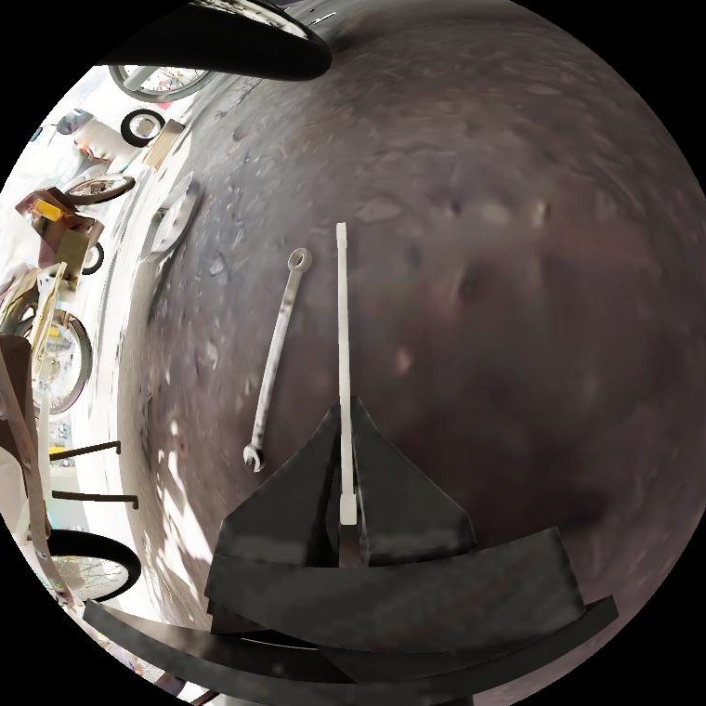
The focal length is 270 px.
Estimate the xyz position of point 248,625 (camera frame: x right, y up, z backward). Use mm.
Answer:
(-32, -83, -46)

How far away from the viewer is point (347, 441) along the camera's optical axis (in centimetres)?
10.0

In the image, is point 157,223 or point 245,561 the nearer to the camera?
point 245,561

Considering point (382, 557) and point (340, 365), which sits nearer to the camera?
point (382, 557)

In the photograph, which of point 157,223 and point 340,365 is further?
point 157,223

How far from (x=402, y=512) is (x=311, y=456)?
33 mm

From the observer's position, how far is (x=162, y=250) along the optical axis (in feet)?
1.138

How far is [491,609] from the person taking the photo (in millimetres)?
25

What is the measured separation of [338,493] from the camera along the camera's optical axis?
0.091 m

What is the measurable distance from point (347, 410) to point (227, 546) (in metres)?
0.073

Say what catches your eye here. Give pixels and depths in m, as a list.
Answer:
- motorcycle (134, 561): 0.408 m
- long off-white bar (346, 484): 0.094 m
- tray (163, 218): 0.408 m
- spanner (256, 442): 0.167 m

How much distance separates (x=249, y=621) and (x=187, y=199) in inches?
18.00

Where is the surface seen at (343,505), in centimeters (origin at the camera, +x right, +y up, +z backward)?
(-0.4, -5.8, -8.9)

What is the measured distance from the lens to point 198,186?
314 millimetres

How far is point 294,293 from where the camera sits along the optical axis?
0.539 feet

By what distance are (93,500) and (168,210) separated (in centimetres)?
60.4

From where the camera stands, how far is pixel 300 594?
3.1 centimetres

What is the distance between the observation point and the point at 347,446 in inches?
3.92
